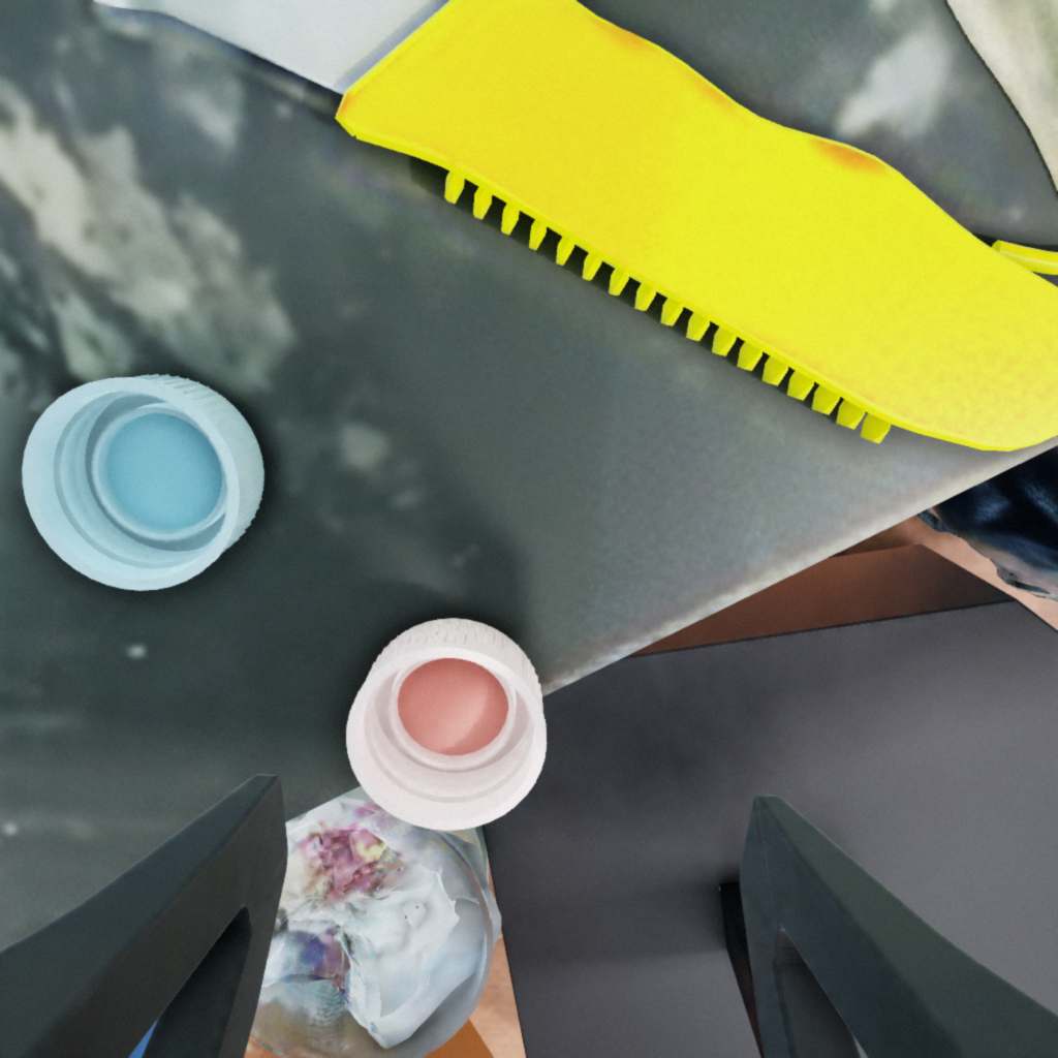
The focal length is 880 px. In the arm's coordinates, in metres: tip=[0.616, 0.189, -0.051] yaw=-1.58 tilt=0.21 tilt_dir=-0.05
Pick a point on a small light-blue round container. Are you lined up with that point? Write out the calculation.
Small light-blue round container: at (179, 452)
Going straight down, the gripper lands at: (518, 678)
Error right in the image ≈ -0.056 m
Error up in the image ≈ 0.037 m
Image right, in the arm's axes = (cos(yaw), sin(yaw)) = (cos(-1.58), sin(-1.58)) = (-0.009, -1.000)
Image up, in the arm's axes = (-sin(yaw), cos(yaw)) = (1.000, -0.009)
Move = error right · image right + error up · image up = -0.056 · (-0.009, -1.000) + 0.037 · (1.000, -0.009) = (0.038, 0.056) m
Goal = tip + move = (0.616, 0.189) + (0.038, 0.056) = (0.654, 0.245) m
Distance to move = √(0.038² + 0.056²) = 0.068 m
Lined up (within 0.02 m)? 0.068 ≥ 0.02, so no
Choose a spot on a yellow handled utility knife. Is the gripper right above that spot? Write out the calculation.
Yellow handled utility knife: at (704, 180)
Going straight down, the gripper lands at: (518, 678)
Error right in the image ≈ 0.022 m
Error up in the image ≈ 0.080 m
Image right, in the arm's axes = (cos(yaw), sin(yaw)) = (cos(-1.58), sin(-1.58)) = (-0.009, -1.000)
Image up, in the arm's axes = (-sin(yaw), cos(yaw)) = (1.000, -0.009)
Move = error right · image right + error up · image up = 0.022 · (-0.009, -1.000) + 0.080 · (1.000, -0.009) = (0.080, -0.023) m
Goal = tip + move = (0.616, 0.189) + (0.080, -0.023) = (0.696, 0.166) m
Distance to move = √(0.080² + (-0.023)²) = 0.083 m
Lined up (within 0.02 m)? 0.083 ≥ 0.02, so no
